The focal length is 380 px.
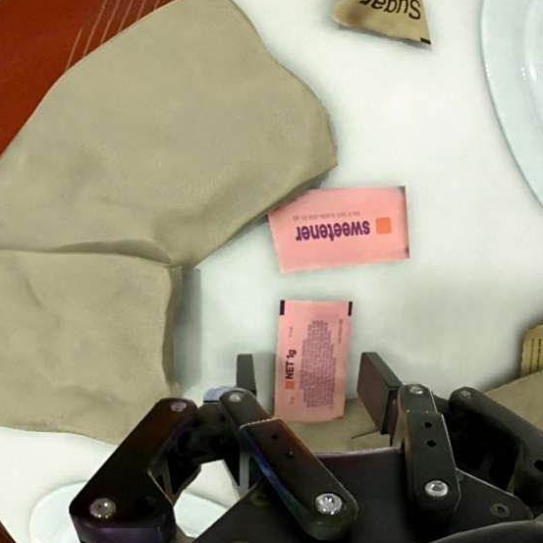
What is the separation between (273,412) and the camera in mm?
181

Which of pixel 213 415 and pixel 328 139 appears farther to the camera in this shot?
pixel 328 139

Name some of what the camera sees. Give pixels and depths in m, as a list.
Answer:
- beige napkin [110,360]: 0.157 m
- brown sugar packet [386,1]: 0.141 m
- pink packet [318,358]: 0.173 m

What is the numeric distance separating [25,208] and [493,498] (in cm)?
20.6

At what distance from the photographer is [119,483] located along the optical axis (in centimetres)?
7.2

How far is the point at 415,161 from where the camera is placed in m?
0.163

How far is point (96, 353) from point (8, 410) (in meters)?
0.079

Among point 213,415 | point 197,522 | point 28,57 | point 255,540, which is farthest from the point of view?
point 28,57

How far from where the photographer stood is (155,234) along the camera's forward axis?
0.149 m

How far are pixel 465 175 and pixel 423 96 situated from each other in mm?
43

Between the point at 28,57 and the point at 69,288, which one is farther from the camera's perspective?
the point at 28,57

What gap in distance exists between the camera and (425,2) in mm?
148

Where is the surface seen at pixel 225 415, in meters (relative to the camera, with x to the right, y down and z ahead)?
(-0.014, 0.044, 0.109)

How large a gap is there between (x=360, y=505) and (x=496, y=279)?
0.155 meters

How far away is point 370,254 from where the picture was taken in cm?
16.8

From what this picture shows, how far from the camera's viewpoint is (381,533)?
0.063 m

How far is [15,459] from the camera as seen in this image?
17.4 centimetres

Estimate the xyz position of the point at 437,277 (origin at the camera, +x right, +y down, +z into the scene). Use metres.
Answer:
(0.083, 0.001, 0.175)
